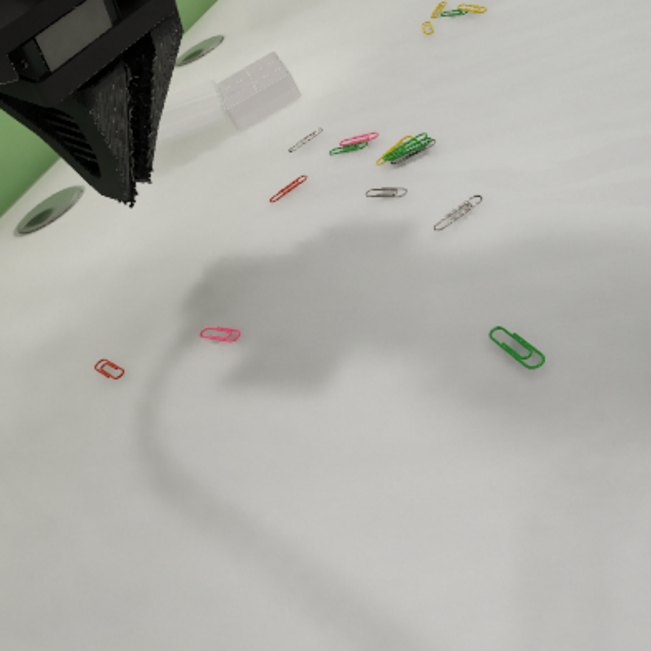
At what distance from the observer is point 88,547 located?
24.2 cm

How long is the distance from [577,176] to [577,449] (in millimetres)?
143

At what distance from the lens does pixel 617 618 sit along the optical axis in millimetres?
129

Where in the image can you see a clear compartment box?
(236, 101)

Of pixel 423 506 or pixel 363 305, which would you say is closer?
pixel 423 506

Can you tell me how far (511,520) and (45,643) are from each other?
0.549 ft

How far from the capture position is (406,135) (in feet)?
1.20

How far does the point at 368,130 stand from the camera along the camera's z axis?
0.40 meters

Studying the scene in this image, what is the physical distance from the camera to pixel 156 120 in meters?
0.27

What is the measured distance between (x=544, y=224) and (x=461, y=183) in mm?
65

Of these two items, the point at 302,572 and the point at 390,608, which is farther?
the point at 302,572

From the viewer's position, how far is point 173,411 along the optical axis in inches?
11.00

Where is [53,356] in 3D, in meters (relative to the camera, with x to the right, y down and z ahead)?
(-0.149, 0.020, 0.374)

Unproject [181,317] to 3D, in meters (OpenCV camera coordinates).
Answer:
(-0.072, -0.002, 0.337)

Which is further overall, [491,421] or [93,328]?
[93,328]

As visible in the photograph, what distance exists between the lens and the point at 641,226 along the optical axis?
8.57 inches

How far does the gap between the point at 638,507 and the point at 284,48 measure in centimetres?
57.2

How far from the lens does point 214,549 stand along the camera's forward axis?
0.21 metres
